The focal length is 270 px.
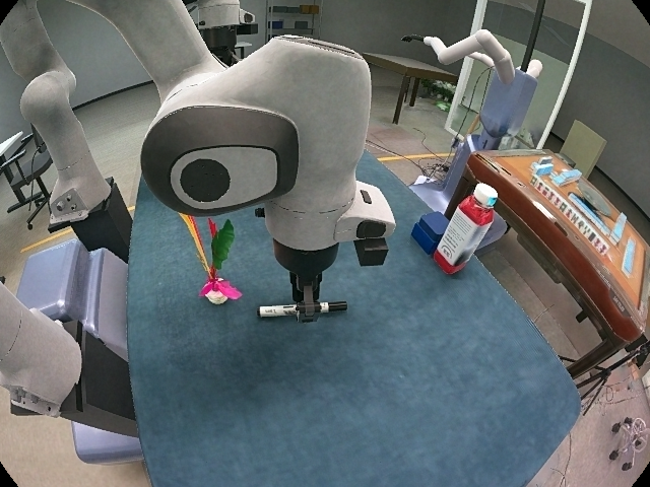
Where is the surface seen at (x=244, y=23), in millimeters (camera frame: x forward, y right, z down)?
(430, -175, -476)

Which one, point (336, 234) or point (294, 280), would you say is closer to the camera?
point (336, 234)

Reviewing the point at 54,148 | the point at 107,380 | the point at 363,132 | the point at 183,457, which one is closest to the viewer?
the point at 363,132

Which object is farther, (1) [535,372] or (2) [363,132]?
(1) [535,372]

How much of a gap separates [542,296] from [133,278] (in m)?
2.11

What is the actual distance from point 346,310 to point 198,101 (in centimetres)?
37.5

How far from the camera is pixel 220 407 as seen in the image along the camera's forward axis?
12.05 inches

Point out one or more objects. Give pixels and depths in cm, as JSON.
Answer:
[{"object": "blue block", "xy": [431, 232], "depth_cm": 51.1}, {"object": "bottle", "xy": [467, 220], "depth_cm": 41.9}, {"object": "colourful feather shuttlecock", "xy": [218, 246], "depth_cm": 34.3}]

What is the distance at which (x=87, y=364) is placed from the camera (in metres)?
0.30

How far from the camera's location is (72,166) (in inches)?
17.34

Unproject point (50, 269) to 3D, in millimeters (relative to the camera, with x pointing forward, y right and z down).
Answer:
(371, -604, 57)

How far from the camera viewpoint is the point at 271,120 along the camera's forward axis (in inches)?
5.92

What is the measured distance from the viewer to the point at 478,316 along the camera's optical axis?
0.44 m

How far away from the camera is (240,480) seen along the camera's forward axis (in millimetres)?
238

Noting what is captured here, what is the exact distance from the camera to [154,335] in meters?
0.36

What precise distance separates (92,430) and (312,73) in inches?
42.70

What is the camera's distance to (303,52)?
0.13m

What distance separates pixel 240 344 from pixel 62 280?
0.42 metres
